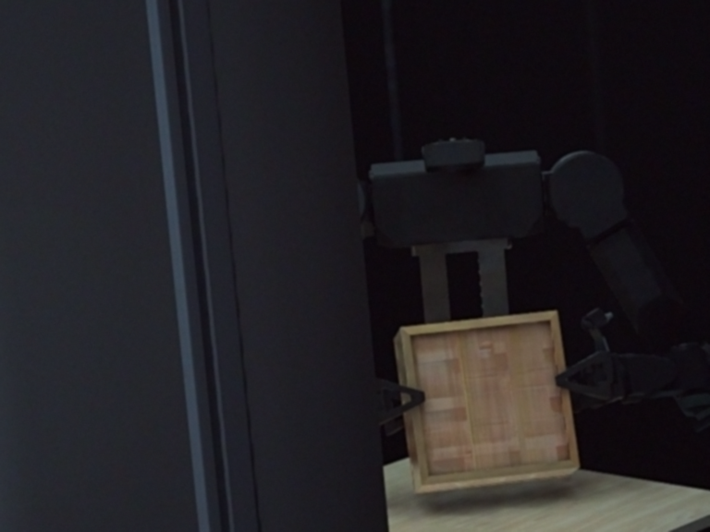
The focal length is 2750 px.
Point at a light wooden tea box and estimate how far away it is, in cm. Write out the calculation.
Location: (479, 403)
Opposite edges: (476, 319), (497, 484)
Size in the image = √((497 − 476)² + (484 − 319)²) = 166 px
Real size ≈ 23.7 cm
Depth = focal length × real size / size in the image = 2750 × 23.7 / 166 = 392.6 cm
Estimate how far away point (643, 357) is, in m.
3.98
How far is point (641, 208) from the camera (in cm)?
505.1
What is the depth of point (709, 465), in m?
5.04
